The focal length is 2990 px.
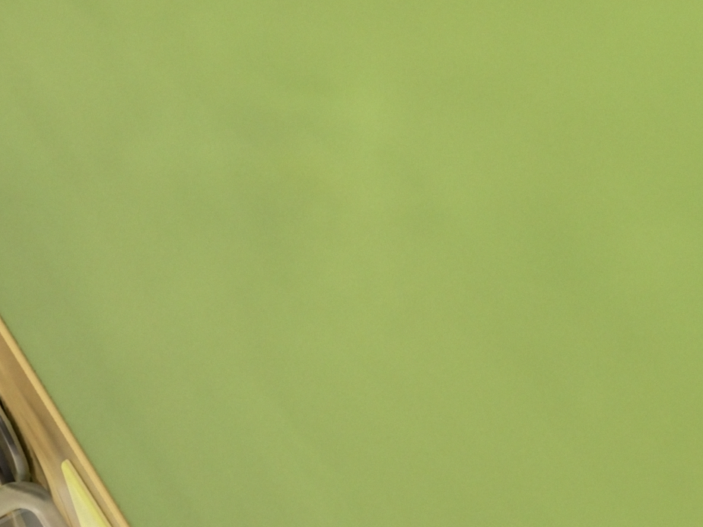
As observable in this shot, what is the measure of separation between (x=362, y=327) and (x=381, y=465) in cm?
5.3

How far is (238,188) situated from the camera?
64.3 cm

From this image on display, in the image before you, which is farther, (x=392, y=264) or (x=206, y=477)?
(x=206, y=477)

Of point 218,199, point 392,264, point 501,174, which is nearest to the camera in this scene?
point 501,174

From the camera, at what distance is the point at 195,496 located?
0.862m

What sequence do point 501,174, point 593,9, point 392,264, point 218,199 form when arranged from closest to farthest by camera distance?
1. point 593,9
2. point 501,174
3. point 392,264
4. point 218,199

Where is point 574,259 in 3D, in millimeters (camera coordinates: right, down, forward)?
(36, -1, 477)

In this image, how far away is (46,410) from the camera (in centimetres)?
100.6

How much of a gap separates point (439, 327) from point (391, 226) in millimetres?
22

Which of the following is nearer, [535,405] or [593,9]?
[593,9]

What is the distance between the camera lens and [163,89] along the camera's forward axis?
0.658 meters

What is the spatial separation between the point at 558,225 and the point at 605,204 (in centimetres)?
2.4

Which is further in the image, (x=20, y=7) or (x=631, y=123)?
(x=20, y=7)

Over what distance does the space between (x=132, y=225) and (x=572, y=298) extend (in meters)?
0.284

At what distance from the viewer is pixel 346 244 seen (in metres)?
0.590

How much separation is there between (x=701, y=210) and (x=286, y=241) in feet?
0.717

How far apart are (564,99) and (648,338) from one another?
43 millimetres

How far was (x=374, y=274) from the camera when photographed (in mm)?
583

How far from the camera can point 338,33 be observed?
0.527 m

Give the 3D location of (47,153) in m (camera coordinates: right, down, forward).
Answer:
(-0.082, -0.030, 0.806)

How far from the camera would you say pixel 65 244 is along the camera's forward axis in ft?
2.780

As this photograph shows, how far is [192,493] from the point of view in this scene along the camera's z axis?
86.3 centimetres

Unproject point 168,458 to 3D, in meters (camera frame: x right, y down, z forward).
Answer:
(-0.053, 0.057, 0.869)
